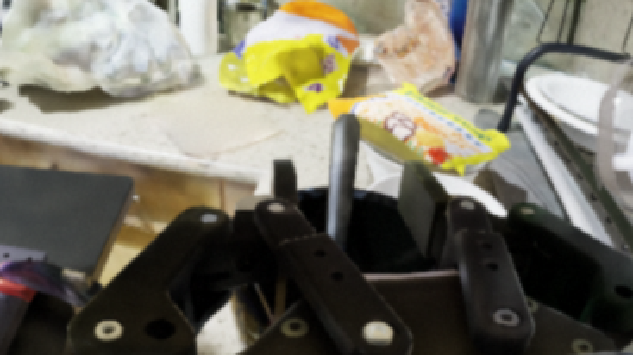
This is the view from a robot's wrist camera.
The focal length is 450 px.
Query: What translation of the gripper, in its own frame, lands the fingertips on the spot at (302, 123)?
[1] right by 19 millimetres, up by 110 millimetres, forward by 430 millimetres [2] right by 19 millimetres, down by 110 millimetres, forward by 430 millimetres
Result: 2
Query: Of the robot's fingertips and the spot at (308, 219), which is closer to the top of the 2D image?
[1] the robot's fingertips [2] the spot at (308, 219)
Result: 1
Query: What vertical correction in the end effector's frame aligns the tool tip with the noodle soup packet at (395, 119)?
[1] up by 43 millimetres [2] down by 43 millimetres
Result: 2
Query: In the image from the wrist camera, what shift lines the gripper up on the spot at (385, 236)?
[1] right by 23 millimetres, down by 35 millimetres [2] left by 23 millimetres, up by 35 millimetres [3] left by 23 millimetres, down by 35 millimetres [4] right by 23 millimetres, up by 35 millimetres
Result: 1
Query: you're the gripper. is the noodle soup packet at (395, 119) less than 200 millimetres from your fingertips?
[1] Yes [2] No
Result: 2
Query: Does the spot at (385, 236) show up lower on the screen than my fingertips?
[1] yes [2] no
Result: 1
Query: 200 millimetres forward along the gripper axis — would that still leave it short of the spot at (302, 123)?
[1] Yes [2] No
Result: 1
